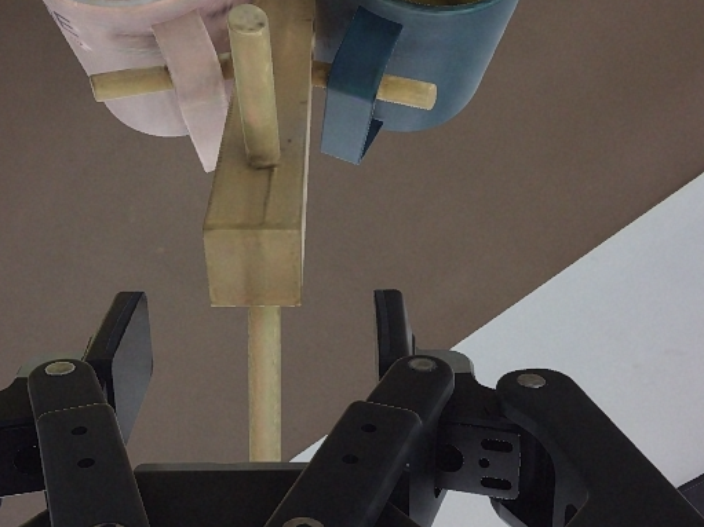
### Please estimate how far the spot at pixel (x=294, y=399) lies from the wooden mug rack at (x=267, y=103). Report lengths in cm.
Around 52.3 centimetres, point to point.

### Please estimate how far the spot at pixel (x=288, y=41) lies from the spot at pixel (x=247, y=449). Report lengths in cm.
Around 50.7 centimetres, point to point.

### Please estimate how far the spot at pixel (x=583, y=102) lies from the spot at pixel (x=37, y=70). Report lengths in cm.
Around 34.4 centimetres, point to point.

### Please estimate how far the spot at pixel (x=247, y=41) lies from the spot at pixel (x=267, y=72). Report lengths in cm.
Around 1.3 centimetres, point to point.

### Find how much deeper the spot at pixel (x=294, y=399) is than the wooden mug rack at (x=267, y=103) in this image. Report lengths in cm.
50.0 centimetres farther.

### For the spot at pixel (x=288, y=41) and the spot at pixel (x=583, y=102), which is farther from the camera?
That would be the spot at pixel (x=583, y=102).

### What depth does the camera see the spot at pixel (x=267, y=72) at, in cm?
Close to 21.6 centimetres.

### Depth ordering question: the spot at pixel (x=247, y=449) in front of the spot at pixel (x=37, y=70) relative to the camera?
No.

